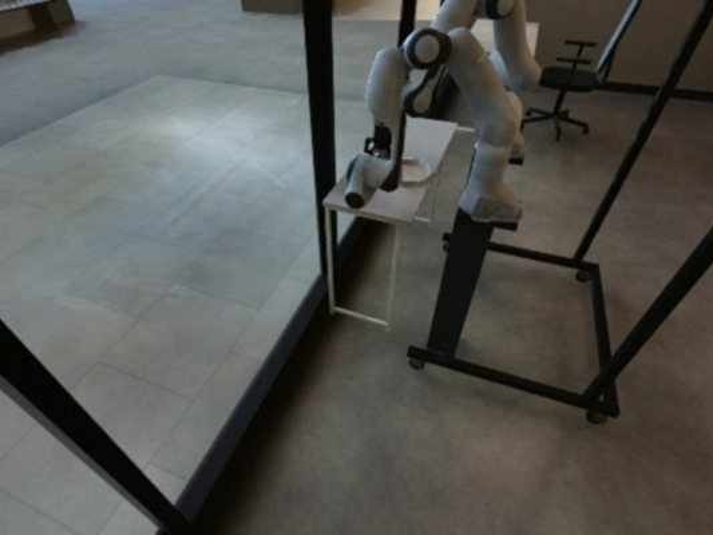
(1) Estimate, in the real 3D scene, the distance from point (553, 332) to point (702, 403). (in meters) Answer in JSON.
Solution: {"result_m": 0.65}
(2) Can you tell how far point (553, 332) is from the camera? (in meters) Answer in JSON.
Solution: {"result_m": 2.12}
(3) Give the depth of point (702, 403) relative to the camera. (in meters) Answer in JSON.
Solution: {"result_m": 1.84}
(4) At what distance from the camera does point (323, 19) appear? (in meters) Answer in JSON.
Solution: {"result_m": 1.39}
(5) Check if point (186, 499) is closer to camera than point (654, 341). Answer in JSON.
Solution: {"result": true}
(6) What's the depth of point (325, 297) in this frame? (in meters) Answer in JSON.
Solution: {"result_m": 2.17}
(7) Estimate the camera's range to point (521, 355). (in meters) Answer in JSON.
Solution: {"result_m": 2.01}
